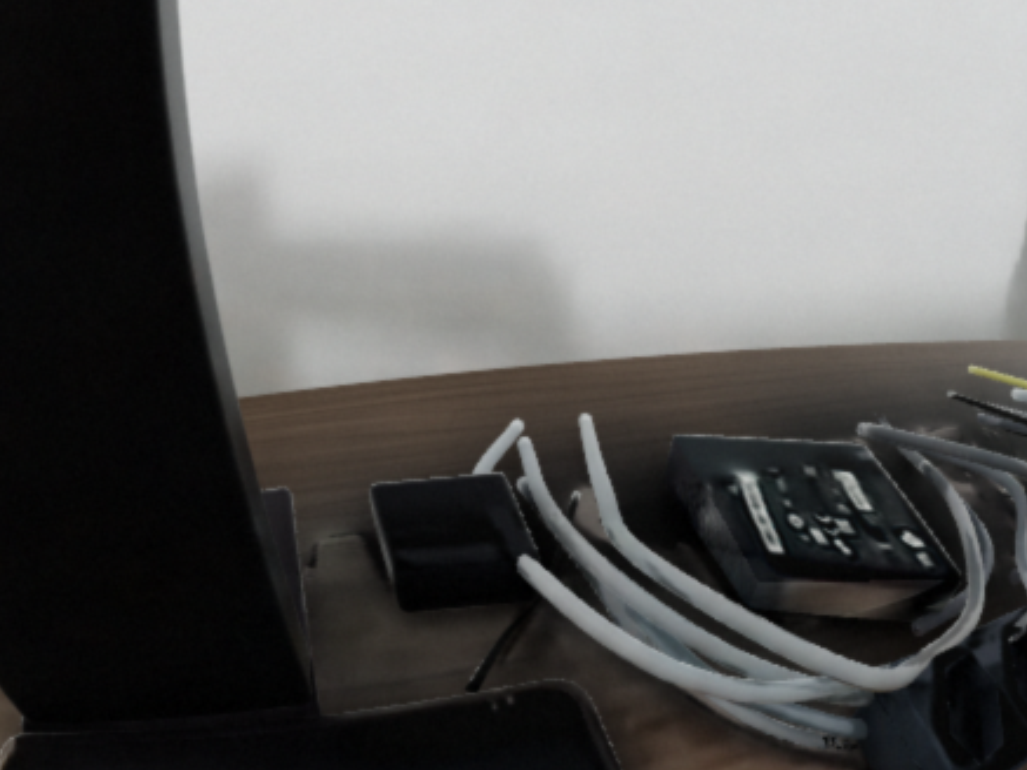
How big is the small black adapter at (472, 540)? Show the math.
Real span ~ 4.7 cm
Endpoints: (380, 550), (531, 535)
Apparent span = sqrt((531 - 380)**2 + (550 - 535)**2) = 152 px
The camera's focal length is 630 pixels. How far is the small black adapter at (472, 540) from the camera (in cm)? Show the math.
Distance = focal length * real span / apparent span = 630 * 4.7 / 152 = 19.5 cm
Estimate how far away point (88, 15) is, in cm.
6.2
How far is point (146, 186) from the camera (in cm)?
8.0
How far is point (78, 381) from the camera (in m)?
0.094
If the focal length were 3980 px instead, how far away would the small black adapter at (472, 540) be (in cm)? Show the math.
Distance = focal length * real span / apparent span = 3980 * 4.7 / 152 = 123.1 cm
